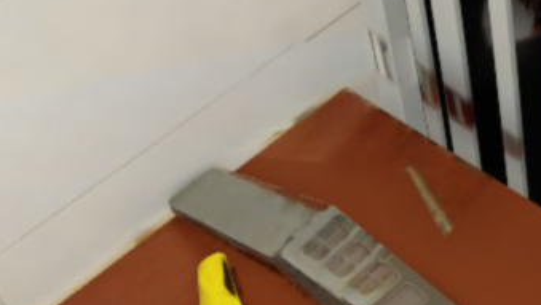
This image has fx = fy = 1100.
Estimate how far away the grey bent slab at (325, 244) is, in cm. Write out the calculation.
True span ~ 10.0 cm
Edge pixels: (297, 284), (346, 217)
Span in pixels = sqrt((346 - 297)**2 + (284 - 217)**2) = 83 px
Distance from the camera = focal length * true span / span in pixels = 1100 * 10.0 / 83 = 132.5 cm
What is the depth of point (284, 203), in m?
1.314
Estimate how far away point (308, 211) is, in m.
1.289
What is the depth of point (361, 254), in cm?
125.5
